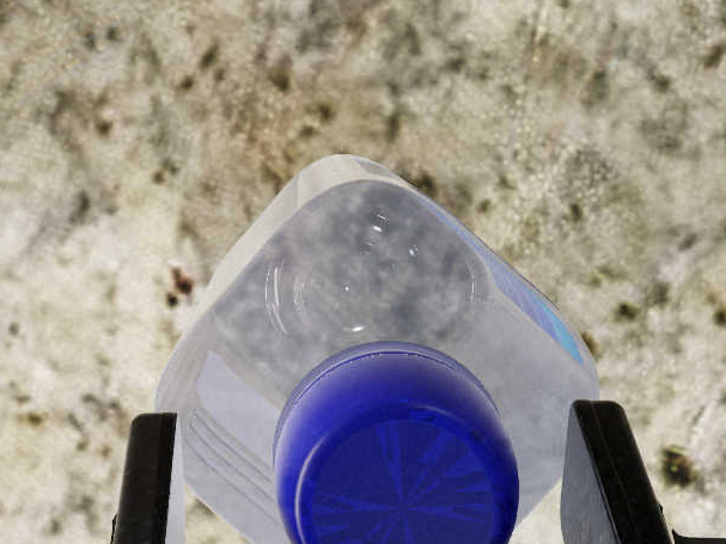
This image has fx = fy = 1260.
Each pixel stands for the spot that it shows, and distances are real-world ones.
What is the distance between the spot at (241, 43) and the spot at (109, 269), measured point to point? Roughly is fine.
About 0.07 m.
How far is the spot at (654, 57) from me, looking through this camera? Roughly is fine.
About 0.33 m.
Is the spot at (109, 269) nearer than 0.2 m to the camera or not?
Nope.
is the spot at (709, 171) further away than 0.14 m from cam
Yep.
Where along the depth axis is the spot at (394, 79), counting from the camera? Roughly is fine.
About 0.32 m.
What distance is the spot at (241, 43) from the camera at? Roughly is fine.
About 0.32 m.
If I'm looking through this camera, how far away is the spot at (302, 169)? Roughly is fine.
About 0.33 m.
